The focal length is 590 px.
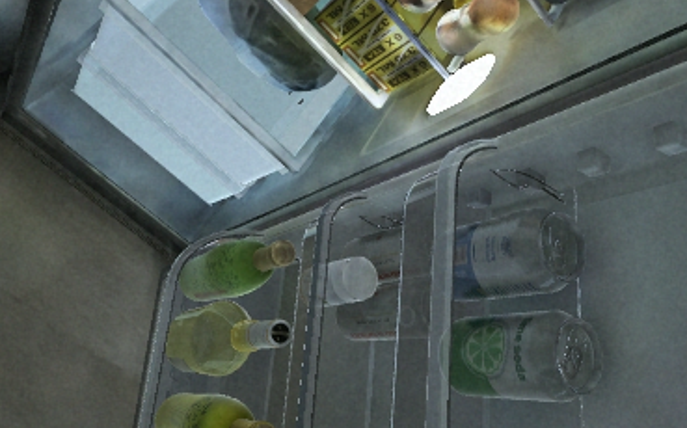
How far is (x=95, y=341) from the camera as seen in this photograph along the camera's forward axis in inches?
53.72

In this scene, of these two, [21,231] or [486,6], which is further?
[21,231]

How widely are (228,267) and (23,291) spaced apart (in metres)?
0.824

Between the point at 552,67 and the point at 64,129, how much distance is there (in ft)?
3.439

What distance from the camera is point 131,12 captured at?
925 mm

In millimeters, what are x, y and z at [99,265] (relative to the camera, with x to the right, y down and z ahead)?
(-552, 116, 1398)

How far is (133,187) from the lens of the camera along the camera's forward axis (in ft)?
4.330

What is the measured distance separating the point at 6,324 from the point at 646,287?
4.152 ft

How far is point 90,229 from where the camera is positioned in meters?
1.402

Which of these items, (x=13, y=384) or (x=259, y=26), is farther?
(x=13, y=384)

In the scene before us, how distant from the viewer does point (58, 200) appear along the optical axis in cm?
137.8

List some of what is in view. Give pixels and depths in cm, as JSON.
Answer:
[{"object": "lime soda can", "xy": [494, 343], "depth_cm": 44.3}, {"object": "crisper drawer", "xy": [162, 80], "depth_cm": 105.6}, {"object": "pale yellow bottle", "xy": [218, 335], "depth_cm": 68.6}]

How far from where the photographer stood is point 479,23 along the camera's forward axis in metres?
0.684

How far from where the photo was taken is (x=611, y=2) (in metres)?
0.570

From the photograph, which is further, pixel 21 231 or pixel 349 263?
pixel 21 231

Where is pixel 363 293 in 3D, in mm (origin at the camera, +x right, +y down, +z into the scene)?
(21, 77, 583)

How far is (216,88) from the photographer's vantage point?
3.207ft

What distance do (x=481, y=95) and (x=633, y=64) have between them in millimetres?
194
